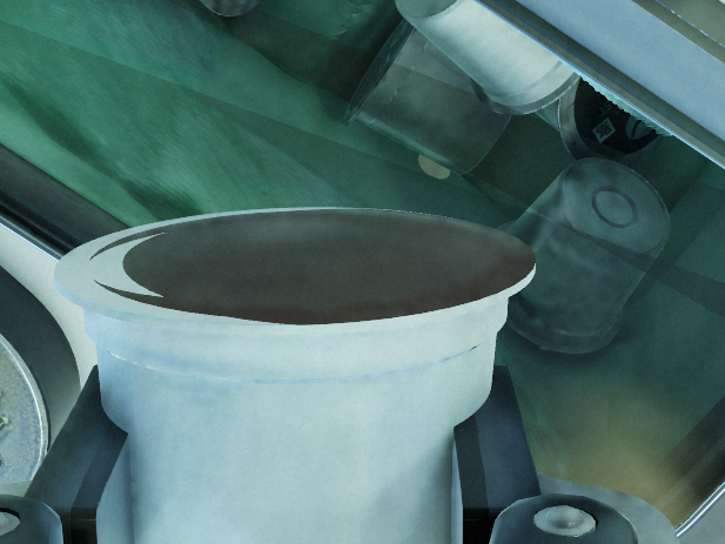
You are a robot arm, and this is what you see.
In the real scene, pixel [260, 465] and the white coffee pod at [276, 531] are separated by 0.7 centimeters, point to point.
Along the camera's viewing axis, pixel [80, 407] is 14.3 centimeters out.
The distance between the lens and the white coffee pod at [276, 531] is 13.3 centimeters.
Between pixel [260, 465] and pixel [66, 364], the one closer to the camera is pixel [260, 465].
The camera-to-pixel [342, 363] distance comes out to 12.7 centimeters.
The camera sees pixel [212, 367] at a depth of 12.7 centimeters.
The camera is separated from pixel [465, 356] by 13.6 centimeters.
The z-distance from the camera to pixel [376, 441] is 13.1 centimeters.
